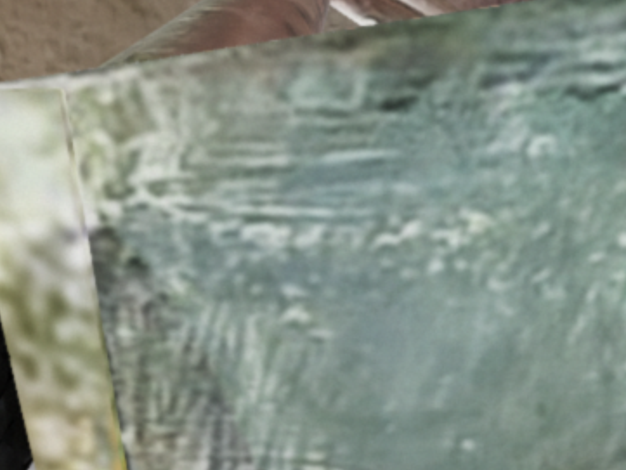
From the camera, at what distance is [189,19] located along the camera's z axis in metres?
0.169

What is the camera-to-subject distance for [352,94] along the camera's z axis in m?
0.081

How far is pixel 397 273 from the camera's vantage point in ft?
0.296

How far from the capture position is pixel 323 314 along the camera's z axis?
0.093m

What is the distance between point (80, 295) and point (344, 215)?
0.033m

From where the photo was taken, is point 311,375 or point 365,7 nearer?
point 311,375

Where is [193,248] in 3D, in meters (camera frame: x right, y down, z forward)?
(-0.014, 0.002, 0.090)

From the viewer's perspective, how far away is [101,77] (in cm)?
8.2

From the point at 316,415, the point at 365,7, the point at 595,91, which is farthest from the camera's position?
the point at 365,7

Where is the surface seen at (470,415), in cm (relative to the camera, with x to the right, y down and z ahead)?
(2.1, 2.4, 9.9)

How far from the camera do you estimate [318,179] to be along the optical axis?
8.6 cm

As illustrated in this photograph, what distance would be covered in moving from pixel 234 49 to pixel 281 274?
0.028 metres

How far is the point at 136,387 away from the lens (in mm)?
99

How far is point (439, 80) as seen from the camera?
8.0 centimetres

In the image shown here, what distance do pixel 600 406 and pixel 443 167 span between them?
4.1 cm

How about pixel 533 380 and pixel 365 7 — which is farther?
pixel 365 7

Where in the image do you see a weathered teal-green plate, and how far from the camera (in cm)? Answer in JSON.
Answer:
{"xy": [313, 198], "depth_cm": 8.7}

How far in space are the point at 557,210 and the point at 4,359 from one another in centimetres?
7.1
